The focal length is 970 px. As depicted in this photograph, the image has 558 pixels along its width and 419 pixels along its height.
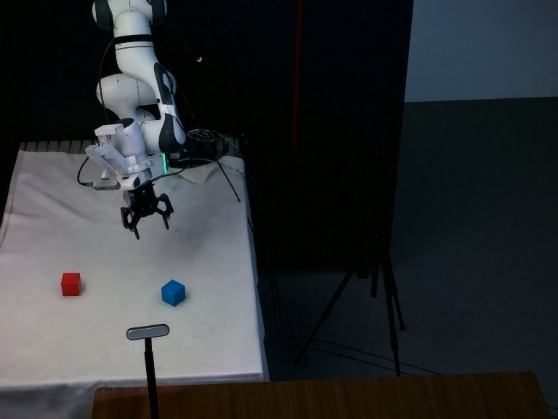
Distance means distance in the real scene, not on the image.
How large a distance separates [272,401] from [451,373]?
127.5 centimetres

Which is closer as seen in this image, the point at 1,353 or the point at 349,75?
the point at 1,353

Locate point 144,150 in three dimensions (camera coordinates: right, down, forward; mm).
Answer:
(-384, -167, 2755)

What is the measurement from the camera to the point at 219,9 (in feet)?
10.935

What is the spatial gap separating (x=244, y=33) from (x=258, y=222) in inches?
32.89

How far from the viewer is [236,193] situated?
329.5 cm

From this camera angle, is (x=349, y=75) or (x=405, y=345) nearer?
(x=349, y=75)

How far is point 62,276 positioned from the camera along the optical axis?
9.385 ft

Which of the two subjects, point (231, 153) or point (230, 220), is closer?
point (230, 220)

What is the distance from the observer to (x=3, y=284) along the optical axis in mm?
2905

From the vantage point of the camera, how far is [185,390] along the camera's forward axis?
260.3 centimetres

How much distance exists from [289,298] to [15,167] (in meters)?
1.246

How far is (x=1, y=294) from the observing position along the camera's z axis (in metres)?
2.868

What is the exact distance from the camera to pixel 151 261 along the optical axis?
299.9cm

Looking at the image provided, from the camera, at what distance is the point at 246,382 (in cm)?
262.9

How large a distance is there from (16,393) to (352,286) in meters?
1.793

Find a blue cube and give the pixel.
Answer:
(170, 294)

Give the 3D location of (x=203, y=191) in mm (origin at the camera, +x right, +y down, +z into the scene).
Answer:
(-256, -61, 3298)
